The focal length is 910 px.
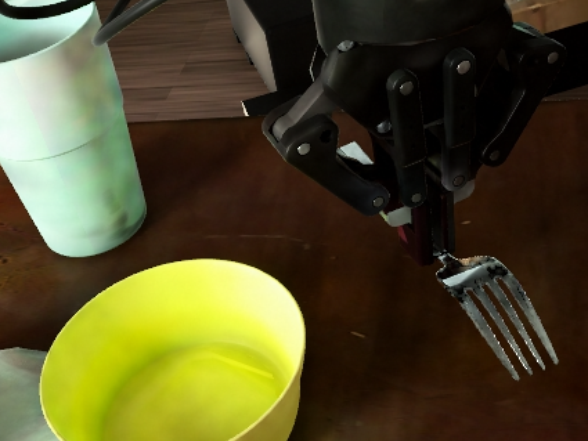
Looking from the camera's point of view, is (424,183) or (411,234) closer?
(424,183)

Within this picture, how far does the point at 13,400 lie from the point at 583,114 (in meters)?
0.373

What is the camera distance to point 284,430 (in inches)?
15.55

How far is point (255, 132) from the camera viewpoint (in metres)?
0.616

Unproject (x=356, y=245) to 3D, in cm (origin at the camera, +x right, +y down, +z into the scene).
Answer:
(3.5, 1.4, 50.9)

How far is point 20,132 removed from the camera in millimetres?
474

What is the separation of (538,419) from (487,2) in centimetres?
18.6

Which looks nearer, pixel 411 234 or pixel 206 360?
pixel 411 234

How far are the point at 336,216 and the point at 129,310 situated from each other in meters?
0.143

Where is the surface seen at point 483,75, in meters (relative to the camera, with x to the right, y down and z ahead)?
(0.077, -0.059, 0.370)

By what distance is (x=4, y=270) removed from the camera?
548mm

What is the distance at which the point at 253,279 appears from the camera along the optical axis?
1.432 feet

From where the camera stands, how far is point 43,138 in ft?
1.566

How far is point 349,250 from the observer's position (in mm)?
507

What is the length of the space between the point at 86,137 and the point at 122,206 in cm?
5.9

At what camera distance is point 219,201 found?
56.3 centimetres

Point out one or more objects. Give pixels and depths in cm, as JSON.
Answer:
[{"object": "silver fork", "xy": [487, 270], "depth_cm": 38.9}, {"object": "pale teal cup", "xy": [42, 120], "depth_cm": 47.0}, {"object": "yellow bowl", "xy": [125, 391], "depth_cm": 45.0}]

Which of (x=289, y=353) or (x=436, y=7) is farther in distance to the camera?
(x=289, y=353)
